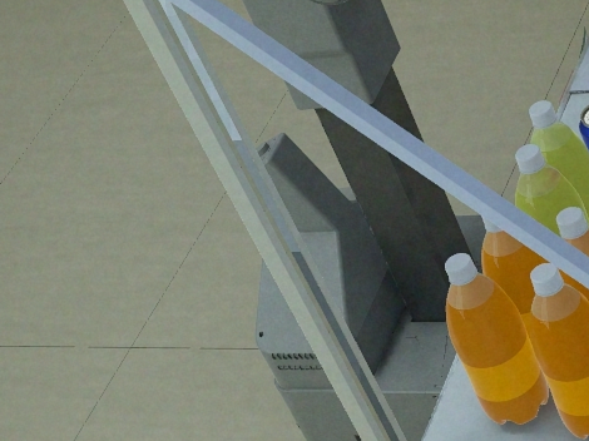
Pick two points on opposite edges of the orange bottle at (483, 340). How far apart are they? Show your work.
Physical span ≈ 8.4 cm
Opposite edges: (456, 352), (524, 324)
Apparent span = √((524 - 456)² + (352 - 324)²) = 74 px
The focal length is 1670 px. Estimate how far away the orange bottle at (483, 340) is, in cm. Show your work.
Distance = focal length × physical span / apparent span = 1670 × 8.4 / 74 = 189.6 cm
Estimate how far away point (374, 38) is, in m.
2.909
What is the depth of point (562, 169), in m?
2.026
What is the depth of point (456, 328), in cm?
187.3
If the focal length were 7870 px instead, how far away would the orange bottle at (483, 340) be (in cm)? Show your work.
Distance = focal length × physical span / apparent span = 7870 × 8.4 / 74 = 893.4 cm
